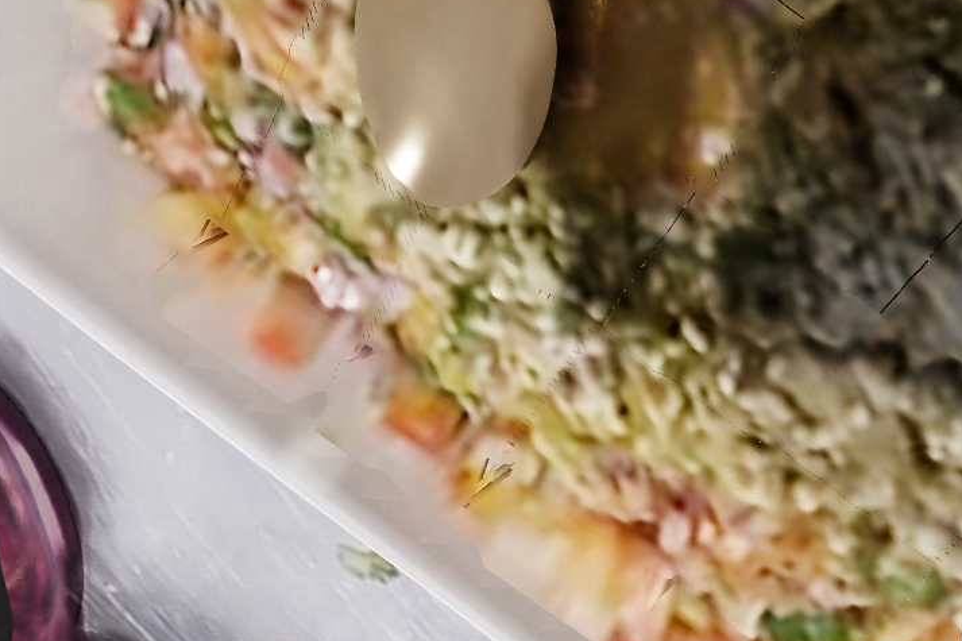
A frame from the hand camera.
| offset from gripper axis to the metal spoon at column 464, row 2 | Left by 0.9 centimeters / up by 1.8 centimeters |
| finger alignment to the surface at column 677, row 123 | Right by 2.7 centimeters / up by 0.0 centimeters |
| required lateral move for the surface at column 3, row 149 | Left |
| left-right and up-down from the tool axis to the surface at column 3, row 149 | Left by 10.5 centimeters / down by 1.7 centimeters |
